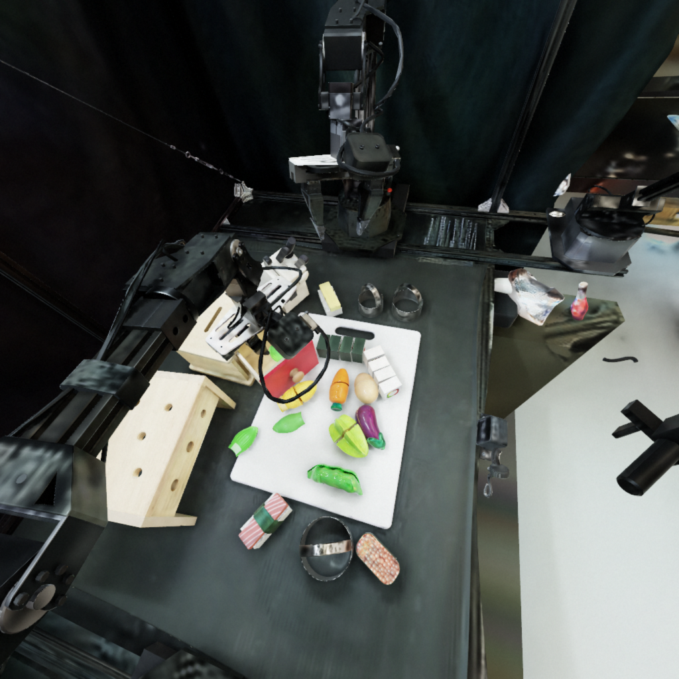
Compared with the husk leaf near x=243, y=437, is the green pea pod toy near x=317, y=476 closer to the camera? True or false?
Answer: True.
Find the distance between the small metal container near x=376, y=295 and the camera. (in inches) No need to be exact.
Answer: 24 in.
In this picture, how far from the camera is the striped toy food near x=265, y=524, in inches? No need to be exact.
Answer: 17 in.
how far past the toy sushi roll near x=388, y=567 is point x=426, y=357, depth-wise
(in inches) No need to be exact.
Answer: 8 in.
